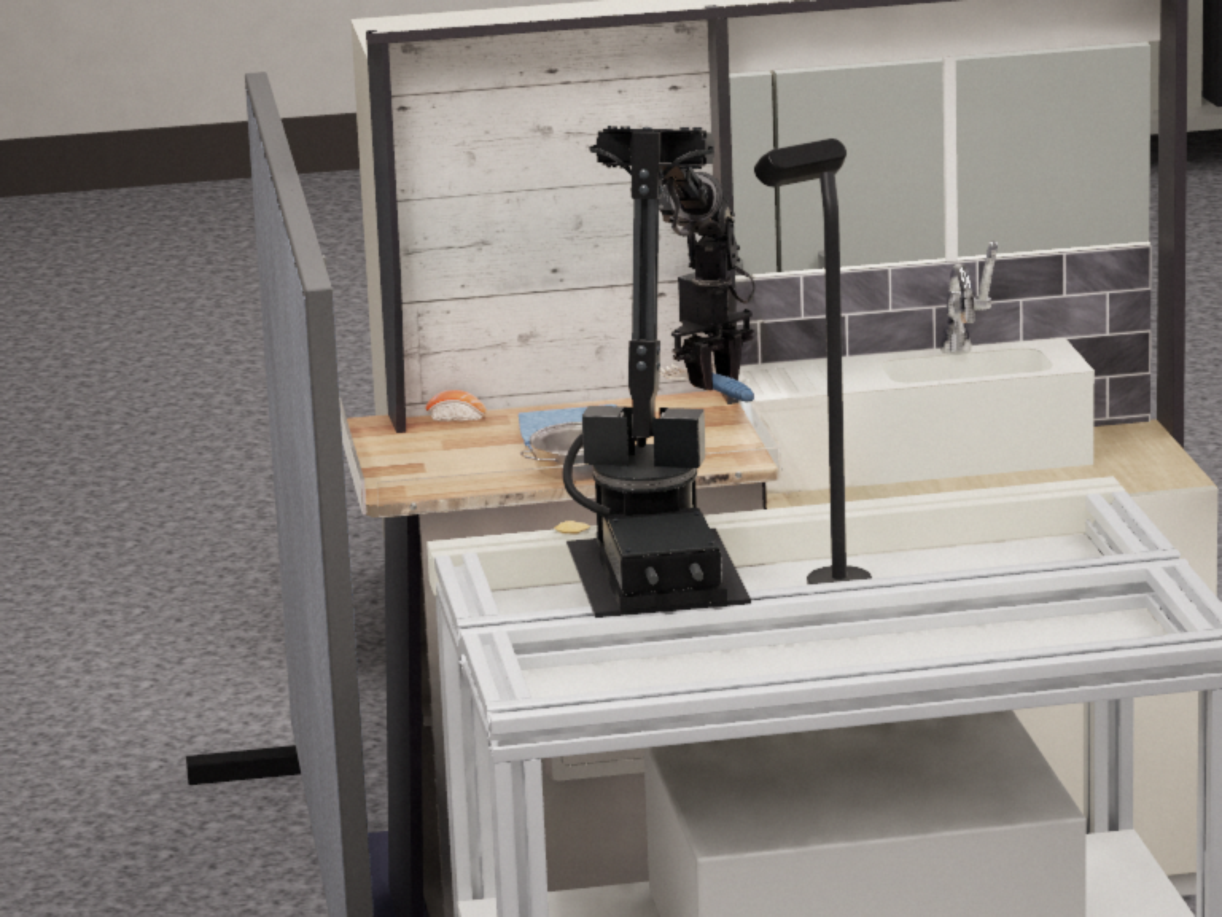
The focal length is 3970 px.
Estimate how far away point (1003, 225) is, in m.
4.672
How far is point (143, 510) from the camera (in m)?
5.368
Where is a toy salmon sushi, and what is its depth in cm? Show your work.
Position in the image: (452, 403)
Edge pixels: (426, 405), (483, 405)
Apparent size = 483 - 426 = 57 px
Real size: about 5.8 cm
Distance = focal length * real size / apparent size = 3970 * 5.8 / 57 = 404.0 cm
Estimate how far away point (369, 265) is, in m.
4.943
